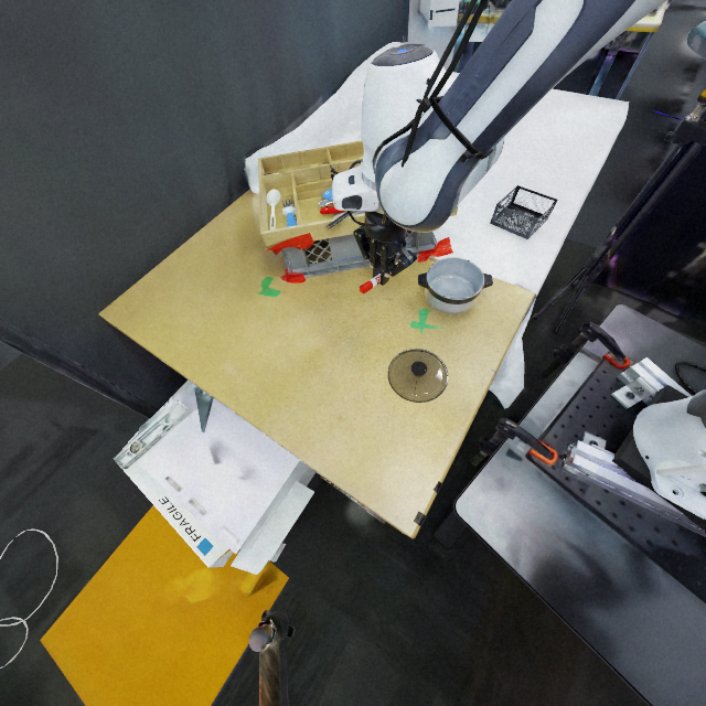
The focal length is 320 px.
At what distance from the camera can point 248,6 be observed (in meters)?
0.828

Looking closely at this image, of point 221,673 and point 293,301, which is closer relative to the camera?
point 293,301

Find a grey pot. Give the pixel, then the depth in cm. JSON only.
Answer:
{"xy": [457, 282], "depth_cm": 78.4}

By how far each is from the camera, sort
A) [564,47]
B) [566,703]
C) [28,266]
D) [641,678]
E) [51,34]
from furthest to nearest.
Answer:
[566,703]
[28,266]
[51,34]
[641,678]
[564,47]

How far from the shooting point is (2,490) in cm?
135.3

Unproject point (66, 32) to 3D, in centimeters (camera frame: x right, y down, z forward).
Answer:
(-52.3, -58.6, 59.2)

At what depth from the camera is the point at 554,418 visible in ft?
1.970

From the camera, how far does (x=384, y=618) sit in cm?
104.9

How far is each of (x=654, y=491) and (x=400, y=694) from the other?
0.984 meters

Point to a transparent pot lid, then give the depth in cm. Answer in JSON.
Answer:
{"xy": [410, 382], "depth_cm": 64.6}

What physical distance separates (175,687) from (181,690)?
2.0 centimetres

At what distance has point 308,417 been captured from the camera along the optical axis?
0.646m

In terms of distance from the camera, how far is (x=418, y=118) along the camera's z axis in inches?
11.35

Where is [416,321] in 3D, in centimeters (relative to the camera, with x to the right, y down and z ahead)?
(14.5, -7.2, 74.2)

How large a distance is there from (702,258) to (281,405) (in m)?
1.772

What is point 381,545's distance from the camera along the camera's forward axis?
1150 mm

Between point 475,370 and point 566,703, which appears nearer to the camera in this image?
point 475,370

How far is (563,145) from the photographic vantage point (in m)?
1.039

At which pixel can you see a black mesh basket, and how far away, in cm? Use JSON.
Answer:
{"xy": [501, 225], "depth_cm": 86.1}

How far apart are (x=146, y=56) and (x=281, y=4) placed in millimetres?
452
